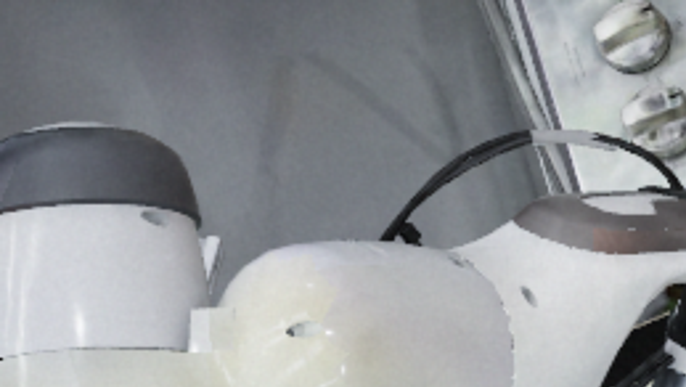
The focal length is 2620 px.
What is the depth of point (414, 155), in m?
2.79
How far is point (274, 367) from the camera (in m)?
1.10
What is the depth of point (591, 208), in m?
1.24
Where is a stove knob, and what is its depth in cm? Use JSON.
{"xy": [618, 38], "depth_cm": 179.0}
